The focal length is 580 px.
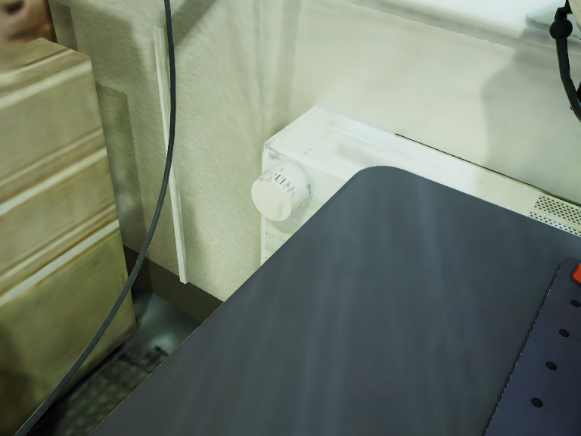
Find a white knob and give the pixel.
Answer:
[281, 188]

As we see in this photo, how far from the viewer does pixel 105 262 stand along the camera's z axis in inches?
41.72

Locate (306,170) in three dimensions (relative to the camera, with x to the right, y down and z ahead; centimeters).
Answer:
(1.8, -5.5, 67.7)

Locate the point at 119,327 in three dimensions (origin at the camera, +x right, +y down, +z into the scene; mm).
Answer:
(-347, 221, 1180)

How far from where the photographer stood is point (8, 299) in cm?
89.6

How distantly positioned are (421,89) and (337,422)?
491mm

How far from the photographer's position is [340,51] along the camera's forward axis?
28.19 inches

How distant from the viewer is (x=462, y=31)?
618 mm

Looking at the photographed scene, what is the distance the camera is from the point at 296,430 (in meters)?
0.273

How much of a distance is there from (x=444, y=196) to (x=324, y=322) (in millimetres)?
148

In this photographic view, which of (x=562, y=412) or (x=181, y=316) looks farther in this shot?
(x=181, y=316)

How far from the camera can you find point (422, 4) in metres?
0.610

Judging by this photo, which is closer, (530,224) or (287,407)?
(287,407)

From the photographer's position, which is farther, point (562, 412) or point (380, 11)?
point (380, 11)

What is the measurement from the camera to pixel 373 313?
1.081 ft

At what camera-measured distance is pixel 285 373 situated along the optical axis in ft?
0.974

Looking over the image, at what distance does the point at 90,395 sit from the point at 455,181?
0.825 m

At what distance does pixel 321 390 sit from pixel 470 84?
0.461 meters
